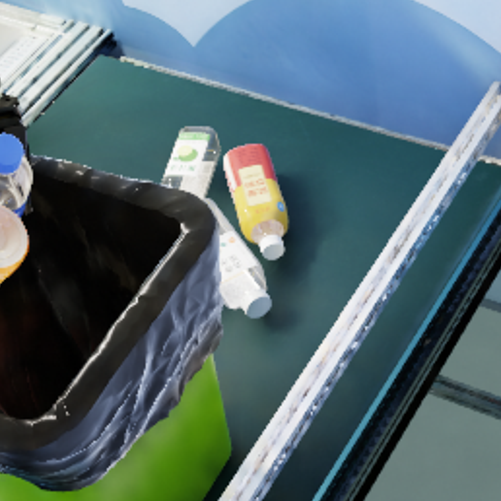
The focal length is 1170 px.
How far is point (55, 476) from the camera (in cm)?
100.8
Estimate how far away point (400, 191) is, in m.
1.60
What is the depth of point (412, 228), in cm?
144.5
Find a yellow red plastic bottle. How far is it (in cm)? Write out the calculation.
Location: (243, 173)
Opposite edges: (233, 200), (279, 187)
Span in the image = sqrt((279 - 233)^2 + (200 - 187)^2) = 48 px
True span ≈ 6.4 cm
Distance from the camera = focal length * true span / span in the image = 1170 * 6.4 / 48 = 156.0 cm
